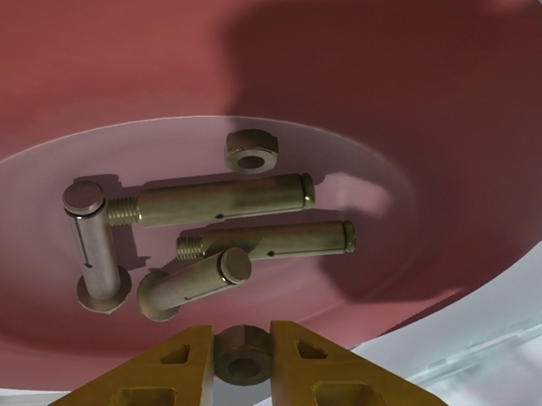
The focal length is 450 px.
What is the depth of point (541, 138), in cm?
9.8
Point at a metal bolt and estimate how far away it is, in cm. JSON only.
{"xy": [90, 242], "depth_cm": 12.9}
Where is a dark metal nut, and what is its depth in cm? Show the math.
Location: (254, 357)
Edges: (213, 355), (272, 355)
Size in the image = 272 - 213 = 59 px
Real size ≈ 1.3 cm
Depth = focal length × real size / size in the image = 450 × 1.3 / 59 = 9.9 cm
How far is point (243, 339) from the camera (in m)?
0.094
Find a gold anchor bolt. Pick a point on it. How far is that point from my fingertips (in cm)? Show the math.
Where the fingertips would meet: at (243, 341), depth ≈ 10.1 cm
Gold anchor bolt: at (150, 203), depth ≈ 12.5 cm
Ahead = object depth - fingertip depth = 12.5 - 10.1 = 2.4 cm
Right of the fingertips ≈ -2.6 cm
Down from the fingertips ≈ -2.9 cm
Total distance = √(ahead² + right² + down²) = √(2.4² + (-2.6)² + (-2.9)²) = 4.6 cm
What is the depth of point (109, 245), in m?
0.136
